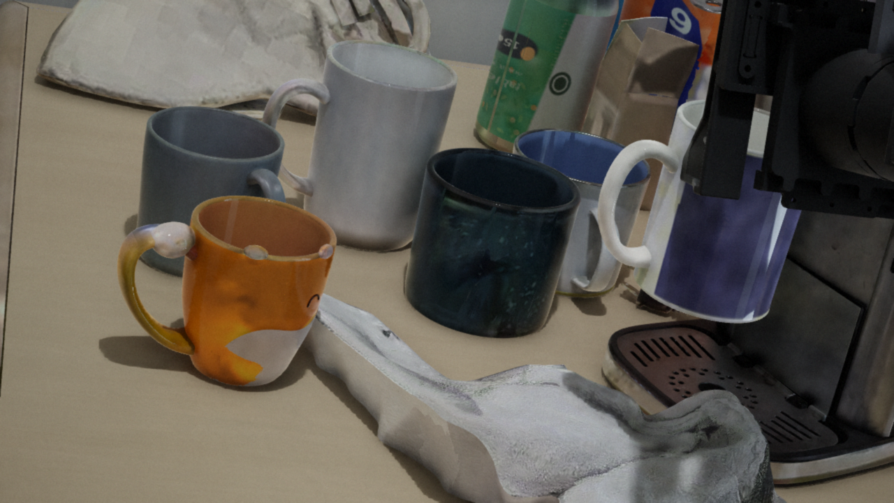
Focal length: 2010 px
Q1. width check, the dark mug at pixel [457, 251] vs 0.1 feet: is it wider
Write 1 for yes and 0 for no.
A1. 1

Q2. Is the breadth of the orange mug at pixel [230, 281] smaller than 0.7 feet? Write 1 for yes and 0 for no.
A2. 1

